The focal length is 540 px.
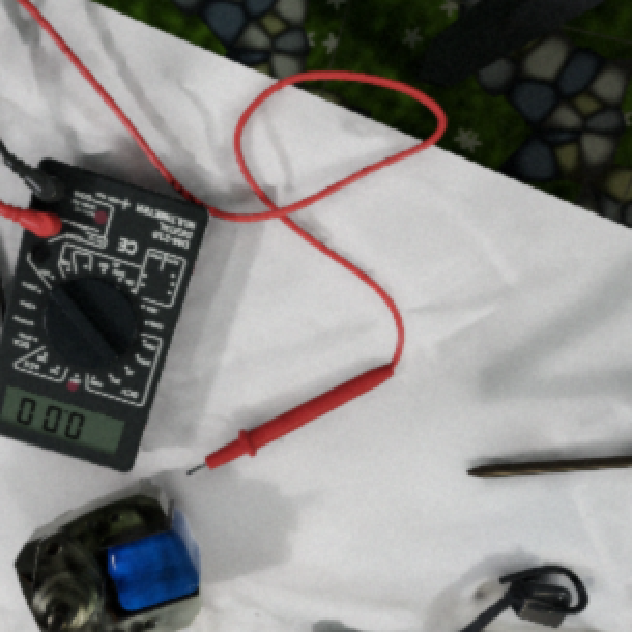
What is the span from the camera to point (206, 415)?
0.248 m

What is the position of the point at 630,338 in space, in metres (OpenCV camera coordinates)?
(0.133, 0.012, 0.276)

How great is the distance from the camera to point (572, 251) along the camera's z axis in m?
0.263

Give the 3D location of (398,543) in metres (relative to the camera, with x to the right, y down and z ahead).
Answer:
(0.036, 0.115, 0.277)

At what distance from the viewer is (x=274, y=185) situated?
234 millimetres

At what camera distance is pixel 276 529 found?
265 millimetres

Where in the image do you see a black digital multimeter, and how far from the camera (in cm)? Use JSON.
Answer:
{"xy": [115, 299], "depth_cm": 20.5}

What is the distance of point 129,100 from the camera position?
21.7cm

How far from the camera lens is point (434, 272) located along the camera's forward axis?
25.4cm

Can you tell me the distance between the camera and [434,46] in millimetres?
698

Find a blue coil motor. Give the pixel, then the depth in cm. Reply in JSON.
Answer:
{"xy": [100, 535], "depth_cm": 21.6}

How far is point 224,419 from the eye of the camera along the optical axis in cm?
25.0
